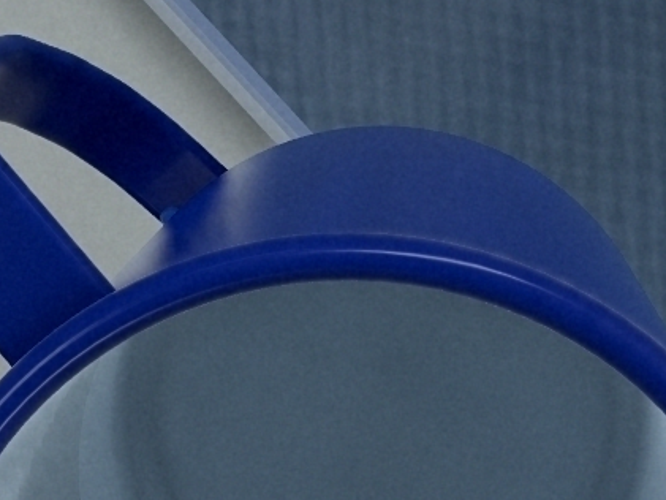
Prompt: Which lies at a shorter distance from the camera: pixel (30, 314) or pixel (208, 450)?
Response: pixel (30, 314)

Prompt: Which one is closer to the lens, pixel (565, 67) or pixel (117, 337), in this image?
Response: pixel (117, 337)

Prompt: How far into the scene is pixel (86, 383), counting from the camera? I need it in m.
Response: 0.185 metres

Prompt: Find the depth of pixel (116, 8). I need it in m.
Response: 0.384 metres

Prompt: What's the camera's distance to pixel (507, 70)? I need it in m.
Response: 0.359 metres

Prompt: Based on this photo, what's the distance between pixel (30, 314) and pixel (117, 337)? I need it in m.
Response: 0.013 metres

Prompt: Report the point-to-point distance between pixel (116, 8) and pixel (86, 383). I need it in m.
Response: 0.211 metres

